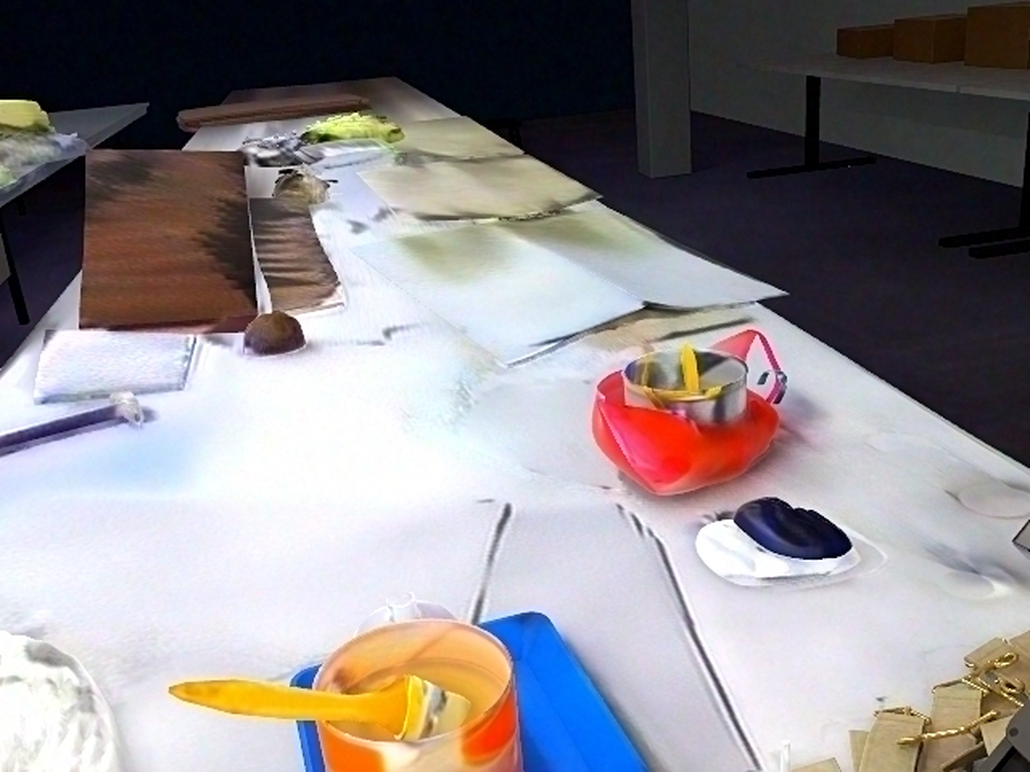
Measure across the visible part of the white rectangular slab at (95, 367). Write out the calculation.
Real span ≈ 25.7 cm
Endpoints: (38, 367), (189, 367)
Span in the image = 189 − 38 = 151 px
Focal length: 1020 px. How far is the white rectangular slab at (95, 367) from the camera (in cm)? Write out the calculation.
Distance = focal length × real span ÷ span in the image = 1020 × 25.7 ÷ 151 = 173.6 cm
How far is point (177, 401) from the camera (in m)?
1.530
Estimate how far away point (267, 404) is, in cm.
150.2
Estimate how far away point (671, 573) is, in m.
0.989
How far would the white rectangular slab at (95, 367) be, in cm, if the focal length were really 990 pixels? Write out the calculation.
Distance = focal length × real span ÷ span in the image = 990 × 25.7 ÷ 151 = 168.5 cm
